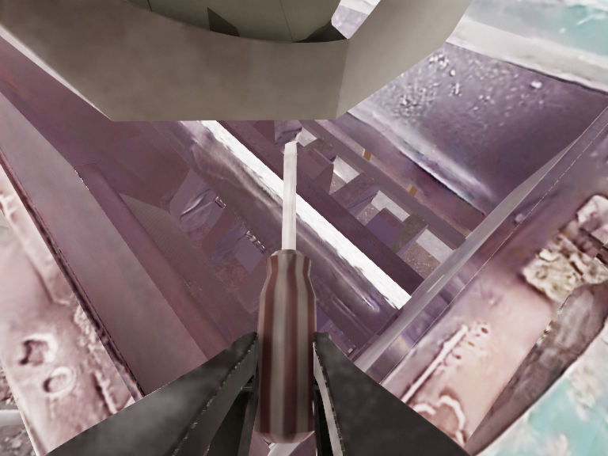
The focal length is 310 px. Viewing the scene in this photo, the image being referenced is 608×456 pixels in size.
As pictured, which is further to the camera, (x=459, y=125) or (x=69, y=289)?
(x=459, y=125)

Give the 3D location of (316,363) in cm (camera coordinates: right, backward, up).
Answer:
(0.3, -8.2, -3.6)

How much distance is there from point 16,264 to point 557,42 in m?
0.517

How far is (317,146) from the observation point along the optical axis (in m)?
0.696

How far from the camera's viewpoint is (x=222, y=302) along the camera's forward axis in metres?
0.656

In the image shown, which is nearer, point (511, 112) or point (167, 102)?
point (167, 102)

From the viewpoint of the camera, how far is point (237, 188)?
41.2 centimetres

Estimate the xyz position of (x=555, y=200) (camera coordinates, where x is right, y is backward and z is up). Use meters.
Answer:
(0.194, -0.238, 0.021)

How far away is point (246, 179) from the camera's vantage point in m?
0.398

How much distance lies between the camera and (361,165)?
2.173ft

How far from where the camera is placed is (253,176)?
38.9 centimetres

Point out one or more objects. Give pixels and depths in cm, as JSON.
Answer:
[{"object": "screwdriver", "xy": [283, 420], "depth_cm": 8.9}]

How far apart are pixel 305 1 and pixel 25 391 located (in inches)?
9.24

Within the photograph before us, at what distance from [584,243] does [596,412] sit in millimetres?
134

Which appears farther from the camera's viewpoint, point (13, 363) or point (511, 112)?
point (511, 112)

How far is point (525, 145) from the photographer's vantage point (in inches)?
18.92

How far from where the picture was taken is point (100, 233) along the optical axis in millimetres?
374

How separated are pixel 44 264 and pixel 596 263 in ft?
1.749
